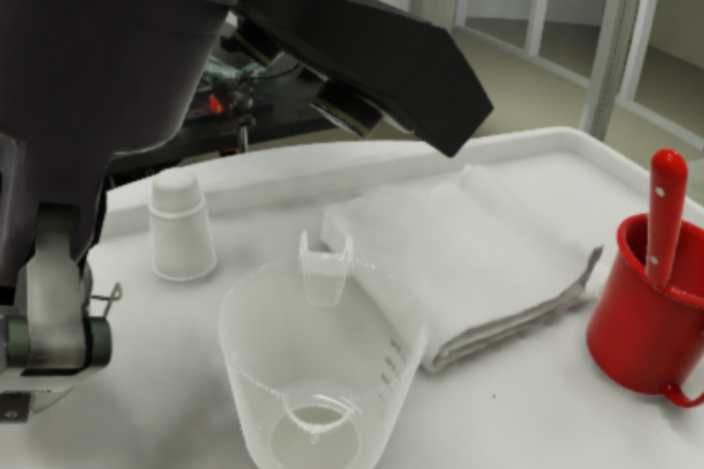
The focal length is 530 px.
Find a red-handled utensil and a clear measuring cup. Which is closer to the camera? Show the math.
Red-handled utensil: at (671, 183), depth ~ 17.8 cm
Clear measuring cup: at (304, 325), depth ~ 25.3 cm
Comparison: 17.8 < 25.3
Answer: red-handled utensil
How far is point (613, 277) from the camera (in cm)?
27.5
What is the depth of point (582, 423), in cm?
25.5
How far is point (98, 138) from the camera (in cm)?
11.0
